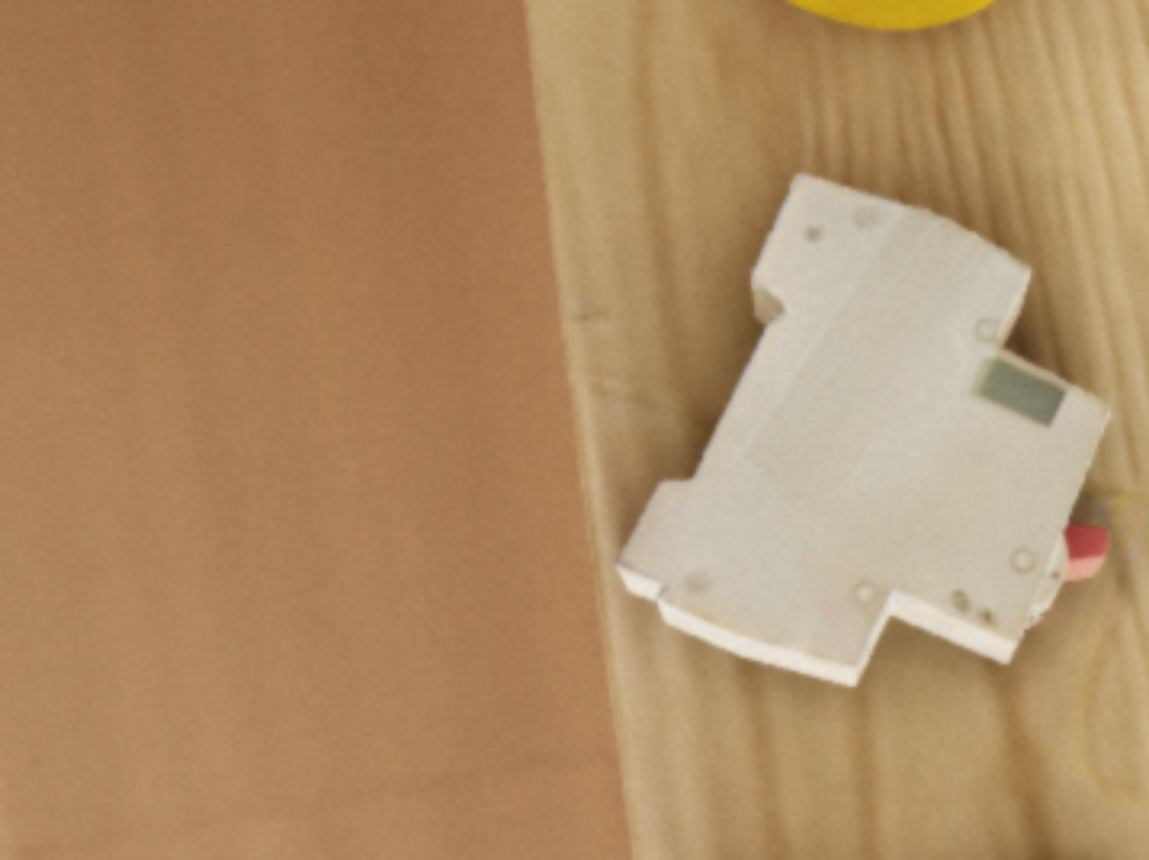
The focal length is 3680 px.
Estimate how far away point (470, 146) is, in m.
1.09
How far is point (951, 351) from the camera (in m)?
0.62
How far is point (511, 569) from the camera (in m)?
1.08
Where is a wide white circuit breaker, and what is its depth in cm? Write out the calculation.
Position in the image: (935, 521)
Endpoints: (807, 673), (1003, 250)
Size in the image = sqrt((1003 - 807)^2 + (673 - 250)^2) = 466 px
Physical size: about 7.8 cm
Depth = focal length * physical size / size in the image = 3680 * 7.8 / 466 = 61.6 cm
